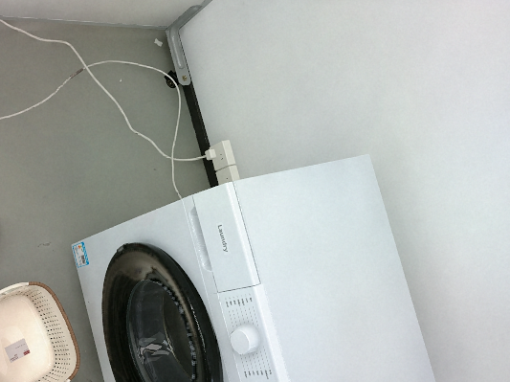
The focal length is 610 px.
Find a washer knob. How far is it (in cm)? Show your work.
Location: (243, 336)
Endpoints: (232, 346), (258, 333)
Span in pixels = sqrt((258 - 232)^2 + (346 - 333)^2) = 29 px
Physical span ≈ 5.6 cm
Depth = focal length * physical span / span in pixels = 610 * 5.6 / 29 = 117.8 cm
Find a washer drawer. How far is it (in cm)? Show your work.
Location: (229, 263)
Endpoints: (212, 187), (239, 287)
Span in pixels = sqrt((239 - 212)^2 + (287 - 187)^2) = 104 px
Physical span ≈ 20.0 cm
Depth = focal length * physical span / span in pixels = 610 * 20.0 / 104 = 117.3 cm
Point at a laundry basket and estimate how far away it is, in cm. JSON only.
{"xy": [2, 340], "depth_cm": 168.8}
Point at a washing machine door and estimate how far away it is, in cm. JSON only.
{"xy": [148, 342], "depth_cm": 149.5}
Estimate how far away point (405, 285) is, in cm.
136.6
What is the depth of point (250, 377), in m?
1.178
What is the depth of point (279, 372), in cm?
113.5
